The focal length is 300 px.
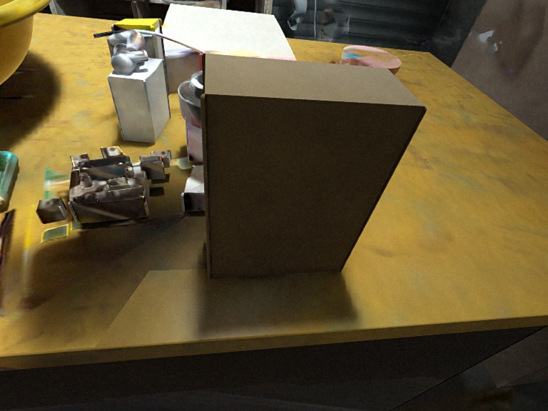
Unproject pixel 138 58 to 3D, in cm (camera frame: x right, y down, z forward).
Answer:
(-13.3, -14.3, 29.6)

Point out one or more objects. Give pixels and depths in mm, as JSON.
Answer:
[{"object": "blocky machine component", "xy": [100, 180], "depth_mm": 258}, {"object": "metal fitting", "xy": [131, 43], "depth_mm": 296}, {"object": "tall carton", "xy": [300, 123], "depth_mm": 146}]

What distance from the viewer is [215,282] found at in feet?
0.77

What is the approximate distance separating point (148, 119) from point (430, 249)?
316mm

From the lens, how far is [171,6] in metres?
0.56

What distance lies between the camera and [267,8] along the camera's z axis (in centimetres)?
127.9

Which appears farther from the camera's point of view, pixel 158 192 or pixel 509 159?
pixel 509 159

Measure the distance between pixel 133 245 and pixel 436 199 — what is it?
0.32 metres

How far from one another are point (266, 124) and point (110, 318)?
169 millimetres

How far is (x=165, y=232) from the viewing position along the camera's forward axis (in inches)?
10.28

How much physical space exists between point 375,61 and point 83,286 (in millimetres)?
460

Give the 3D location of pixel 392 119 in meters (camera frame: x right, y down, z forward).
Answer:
(0.060, -0.043, 0.153)

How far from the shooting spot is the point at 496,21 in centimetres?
108.1

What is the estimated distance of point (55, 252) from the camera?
23.4cm

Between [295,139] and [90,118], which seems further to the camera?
[90,118]

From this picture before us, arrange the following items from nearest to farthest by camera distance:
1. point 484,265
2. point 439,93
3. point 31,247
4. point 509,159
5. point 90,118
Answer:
point 31,247
point 484,265
point 90,118
point 509,159
point 439,93

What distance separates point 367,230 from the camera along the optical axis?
294 mm

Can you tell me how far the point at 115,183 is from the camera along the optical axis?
251 mm
